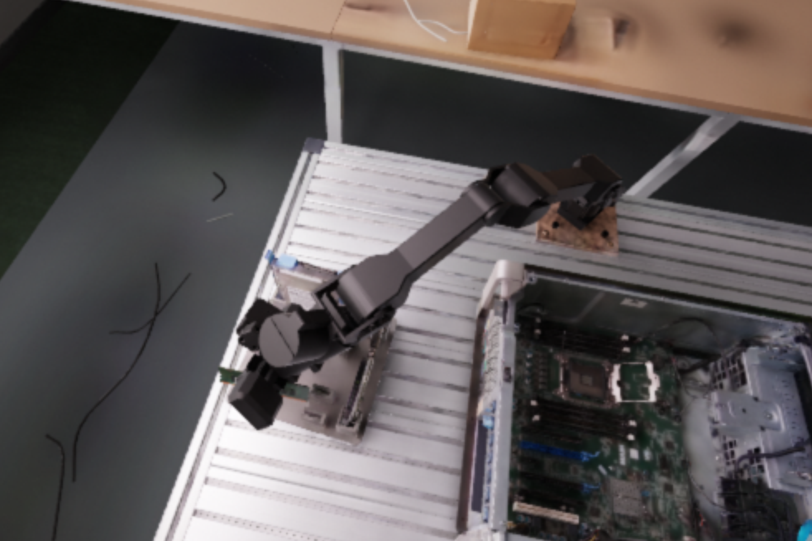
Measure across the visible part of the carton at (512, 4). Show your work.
Actual size ≈ 25.7 cm
Edges: (471, 0), (573, 12)
Size in the image = √((573 − 471)² + (12 − 0)²) = 103 px
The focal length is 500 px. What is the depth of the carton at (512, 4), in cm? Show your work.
Depth = focal length × actual size ÷ size in the image = 500 × 25.7 ÷ 103 = 124.8 cm
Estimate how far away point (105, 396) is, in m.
1.552
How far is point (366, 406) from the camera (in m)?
0.776
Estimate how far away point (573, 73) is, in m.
1.353
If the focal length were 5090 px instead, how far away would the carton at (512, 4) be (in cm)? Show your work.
Depth = focal length × actual size ÷ size in the image = 5090 × 25.7 ÷ 103 = 1270.0 cm
